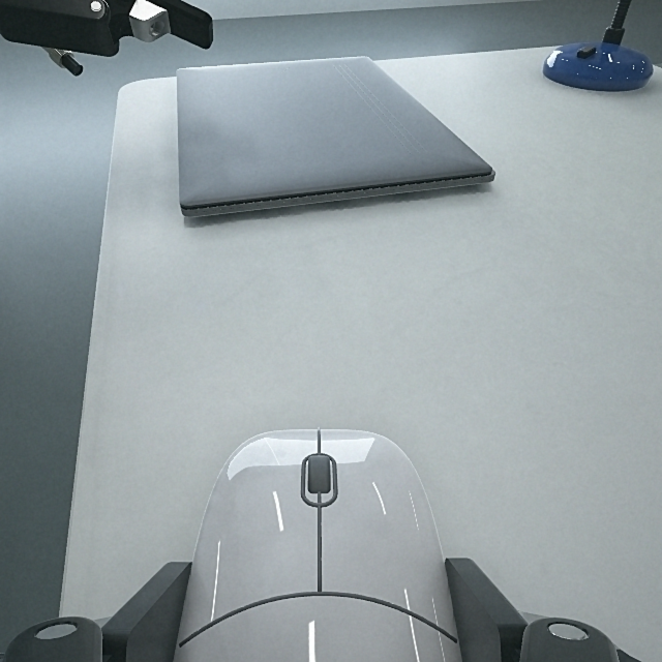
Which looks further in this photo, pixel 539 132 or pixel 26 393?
pixel 26 393

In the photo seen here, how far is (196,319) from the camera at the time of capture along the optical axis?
0.244m

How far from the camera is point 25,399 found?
1172 millimetres

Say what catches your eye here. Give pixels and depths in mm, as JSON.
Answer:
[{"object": "gray notebook", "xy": [259, 156], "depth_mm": 345}, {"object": "blue desk lamp", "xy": [621, 66], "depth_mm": 491}]

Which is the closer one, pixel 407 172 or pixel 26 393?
pixel 407 172

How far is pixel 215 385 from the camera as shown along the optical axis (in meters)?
0.212

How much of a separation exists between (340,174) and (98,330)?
0.180 metres

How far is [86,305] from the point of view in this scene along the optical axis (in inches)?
56.36

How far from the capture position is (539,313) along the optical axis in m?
0.246

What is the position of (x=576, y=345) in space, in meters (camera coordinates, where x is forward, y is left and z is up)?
(0.229, -0.114, -0.007)

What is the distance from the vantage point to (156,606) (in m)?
0.088

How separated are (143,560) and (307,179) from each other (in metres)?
0.240

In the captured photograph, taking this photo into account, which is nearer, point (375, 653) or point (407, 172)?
point (375, 653)

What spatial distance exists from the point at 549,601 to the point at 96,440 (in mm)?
167

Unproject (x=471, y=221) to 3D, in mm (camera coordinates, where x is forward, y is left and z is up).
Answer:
(312, -89, 69)

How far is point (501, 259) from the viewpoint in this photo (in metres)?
0.281

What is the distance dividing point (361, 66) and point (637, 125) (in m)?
0.268

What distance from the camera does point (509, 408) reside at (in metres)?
0.202
